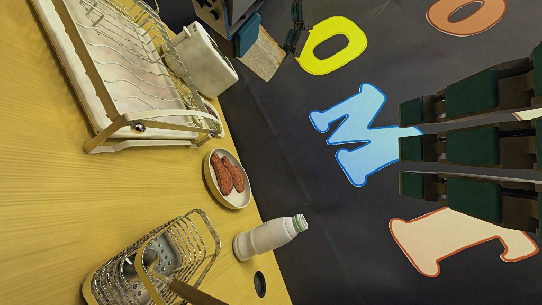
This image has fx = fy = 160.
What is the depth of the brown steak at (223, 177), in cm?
51.6
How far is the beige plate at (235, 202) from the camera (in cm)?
51.2
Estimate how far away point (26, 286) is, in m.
0.148
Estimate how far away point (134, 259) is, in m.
0.206
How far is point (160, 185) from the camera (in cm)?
31.5
